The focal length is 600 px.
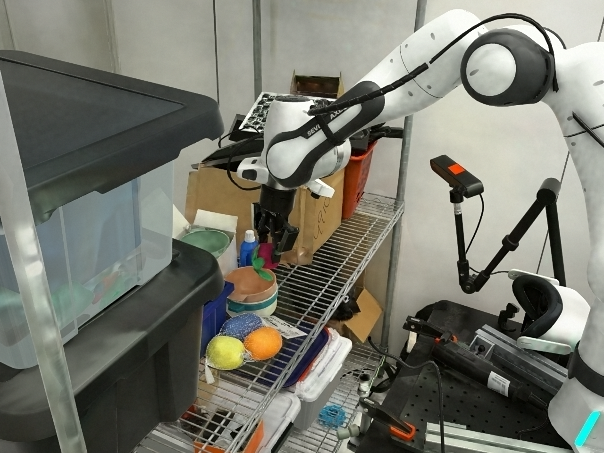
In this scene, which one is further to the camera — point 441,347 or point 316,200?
point 316,200

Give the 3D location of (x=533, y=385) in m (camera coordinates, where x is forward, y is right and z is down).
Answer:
(1.130, 0.437, 0.300)

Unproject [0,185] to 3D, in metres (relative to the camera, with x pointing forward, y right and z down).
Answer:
(0.497, -0.250, -0.034)

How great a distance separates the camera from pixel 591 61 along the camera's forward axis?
779 millimetres

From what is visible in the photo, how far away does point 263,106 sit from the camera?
1.70 m

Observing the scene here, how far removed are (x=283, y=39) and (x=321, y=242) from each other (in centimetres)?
68.8

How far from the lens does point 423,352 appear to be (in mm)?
1219

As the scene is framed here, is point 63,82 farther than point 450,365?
No

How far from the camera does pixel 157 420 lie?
1.07m

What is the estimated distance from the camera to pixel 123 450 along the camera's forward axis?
1000 mm

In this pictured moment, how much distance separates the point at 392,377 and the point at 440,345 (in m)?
0.96

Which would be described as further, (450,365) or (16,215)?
(450,365)

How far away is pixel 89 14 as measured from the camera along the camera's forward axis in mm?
2013

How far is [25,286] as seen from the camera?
0.55 meters

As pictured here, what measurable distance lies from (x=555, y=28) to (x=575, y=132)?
2.958 ft

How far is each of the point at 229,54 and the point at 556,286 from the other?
127.8 cm

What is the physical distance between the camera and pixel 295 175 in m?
1.04
